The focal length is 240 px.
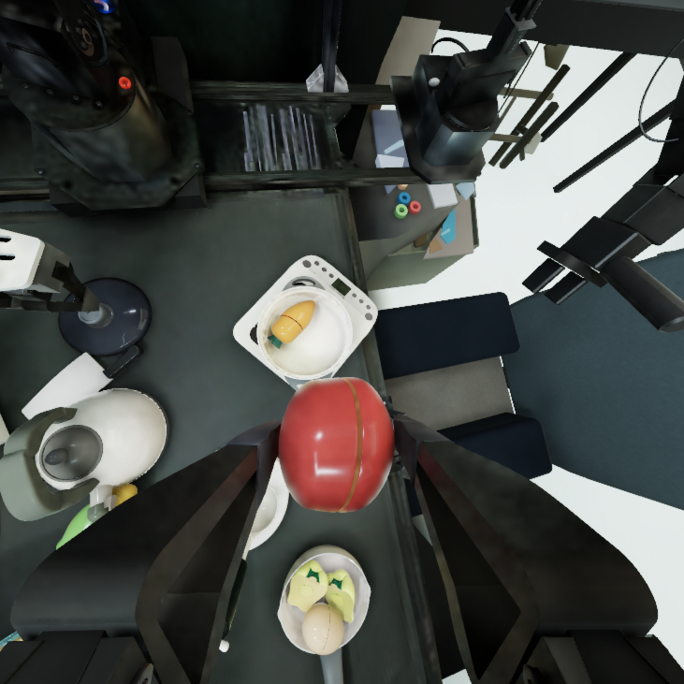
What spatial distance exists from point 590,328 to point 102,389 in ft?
2.888

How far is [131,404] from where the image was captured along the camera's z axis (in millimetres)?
300

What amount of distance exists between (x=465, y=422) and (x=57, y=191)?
0.889 meters

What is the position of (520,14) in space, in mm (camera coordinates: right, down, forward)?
(205, -377, 264)

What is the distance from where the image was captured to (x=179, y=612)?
6.6cm

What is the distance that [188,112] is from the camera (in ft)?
1.119

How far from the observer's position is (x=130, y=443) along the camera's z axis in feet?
0.929

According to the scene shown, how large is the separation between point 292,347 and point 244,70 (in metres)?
0.517

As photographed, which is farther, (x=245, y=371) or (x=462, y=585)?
(x=245, y=371)

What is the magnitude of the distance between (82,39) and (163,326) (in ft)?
0.962

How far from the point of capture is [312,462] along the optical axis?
3.34 inches

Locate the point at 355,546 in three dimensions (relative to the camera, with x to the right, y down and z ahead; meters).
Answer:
(0.019, 0.305, 0.362)

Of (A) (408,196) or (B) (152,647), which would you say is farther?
(A) (408,196)

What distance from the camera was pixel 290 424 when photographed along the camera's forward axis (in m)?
0.095

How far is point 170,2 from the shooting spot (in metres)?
0.339

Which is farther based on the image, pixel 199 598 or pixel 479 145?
pixel 479 145

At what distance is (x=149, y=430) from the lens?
0.303m
